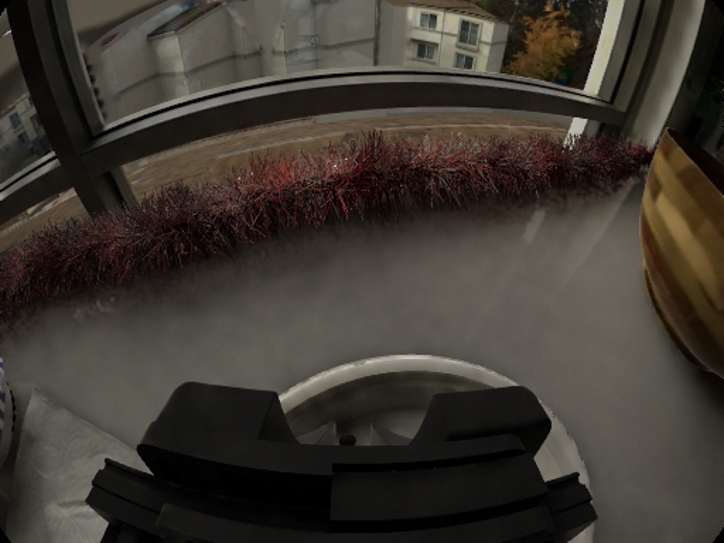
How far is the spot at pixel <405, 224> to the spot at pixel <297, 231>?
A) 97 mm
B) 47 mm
A) 97 mm
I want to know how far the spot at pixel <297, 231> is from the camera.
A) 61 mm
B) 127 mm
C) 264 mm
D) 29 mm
C) 264 mm
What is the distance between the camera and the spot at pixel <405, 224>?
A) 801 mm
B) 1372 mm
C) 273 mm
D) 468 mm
C) 273 mm
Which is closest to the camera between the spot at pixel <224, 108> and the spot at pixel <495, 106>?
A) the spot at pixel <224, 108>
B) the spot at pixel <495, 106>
A) the spot at pixel <224, 108>
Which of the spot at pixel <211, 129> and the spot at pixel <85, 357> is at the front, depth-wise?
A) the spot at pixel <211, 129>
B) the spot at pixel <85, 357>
B) the spot at pixel <85, 357>
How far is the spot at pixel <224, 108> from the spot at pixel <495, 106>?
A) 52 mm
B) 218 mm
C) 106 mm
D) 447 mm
D) 447 mm
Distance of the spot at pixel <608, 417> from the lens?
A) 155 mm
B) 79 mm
A) 155 mm
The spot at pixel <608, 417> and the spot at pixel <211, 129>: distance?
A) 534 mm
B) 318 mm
A) 534 mm
